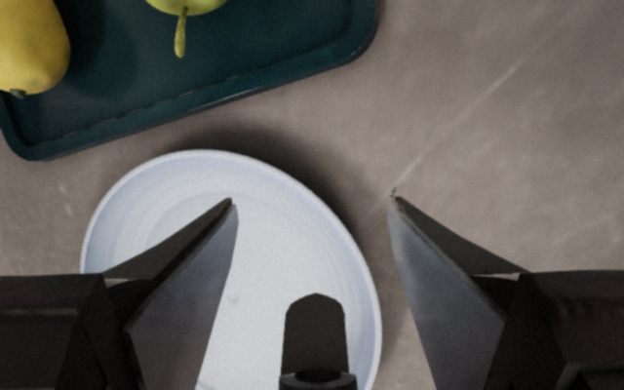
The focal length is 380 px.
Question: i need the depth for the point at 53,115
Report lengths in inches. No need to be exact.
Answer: 10 in

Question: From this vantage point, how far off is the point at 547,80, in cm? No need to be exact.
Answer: 18 cm

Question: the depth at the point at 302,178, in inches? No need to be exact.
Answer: 9 in

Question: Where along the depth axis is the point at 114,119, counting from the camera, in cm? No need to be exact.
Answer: 24 cm

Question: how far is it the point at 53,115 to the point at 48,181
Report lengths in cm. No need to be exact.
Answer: 5 cm

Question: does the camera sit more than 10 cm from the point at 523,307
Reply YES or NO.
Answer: NO

